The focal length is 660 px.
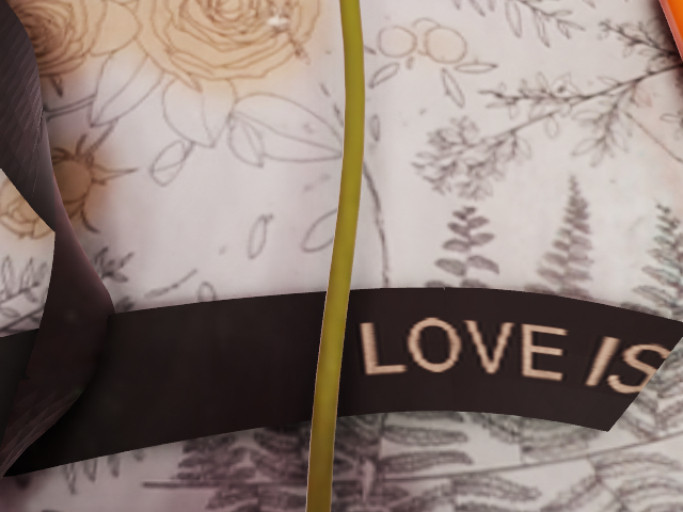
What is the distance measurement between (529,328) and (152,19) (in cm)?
10.2

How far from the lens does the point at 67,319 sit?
0.103m

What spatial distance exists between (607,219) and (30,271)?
0.112 meters

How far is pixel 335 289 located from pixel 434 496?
0.041 metres

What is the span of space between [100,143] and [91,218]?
0.016 metres

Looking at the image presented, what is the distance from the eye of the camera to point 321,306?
12.1 centimetres

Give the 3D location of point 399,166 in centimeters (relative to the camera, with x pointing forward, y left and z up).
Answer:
(13.4, -1.2, 1.8)

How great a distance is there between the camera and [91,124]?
0.445 ft

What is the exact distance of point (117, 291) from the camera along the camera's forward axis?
12.4 centimetres

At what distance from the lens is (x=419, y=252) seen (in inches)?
5.03

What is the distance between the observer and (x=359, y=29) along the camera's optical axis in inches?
4.66

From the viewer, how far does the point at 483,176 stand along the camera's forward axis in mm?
133

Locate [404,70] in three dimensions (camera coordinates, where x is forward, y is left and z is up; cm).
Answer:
(14.1, -1.4, 4.0)

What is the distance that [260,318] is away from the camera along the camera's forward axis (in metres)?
0.120

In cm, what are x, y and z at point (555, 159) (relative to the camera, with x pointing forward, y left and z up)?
(13.4, -4.4, 2.0)

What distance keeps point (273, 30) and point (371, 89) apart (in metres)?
0.026

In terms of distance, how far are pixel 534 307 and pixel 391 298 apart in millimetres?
26

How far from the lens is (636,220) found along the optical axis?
0.130 metres

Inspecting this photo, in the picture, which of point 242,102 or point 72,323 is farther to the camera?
point 242,102

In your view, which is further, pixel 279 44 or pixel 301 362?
pixel 279 44

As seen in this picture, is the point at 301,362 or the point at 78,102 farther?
the point at 78,102
